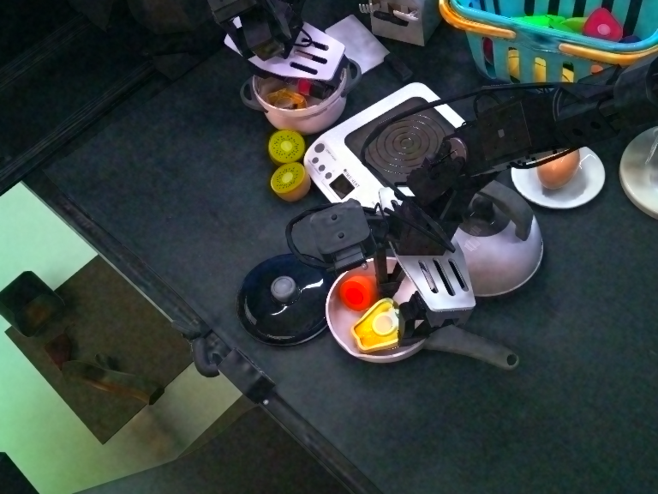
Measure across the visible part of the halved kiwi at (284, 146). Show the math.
Physical size ≈ 4.6 cm
Edge pixels: (268, 150), (304, 142)
Size in pixels = √((304 − 268)² + (150 − 142)²) = 37 px
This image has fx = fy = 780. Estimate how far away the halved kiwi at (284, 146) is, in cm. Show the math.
Depth = focal length × physical size / size in pixels = 780 × 4.6 / 37 = 97.0 cm
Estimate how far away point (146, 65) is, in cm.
107.5
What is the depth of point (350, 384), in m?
0.783
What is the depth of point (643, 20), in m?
0.943
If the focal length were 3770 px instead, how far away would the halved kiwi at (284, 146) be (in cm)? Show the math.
Depth = focal length × physical size / size in pixels = 3770 × 4.6 / 37 = 468.7 cm
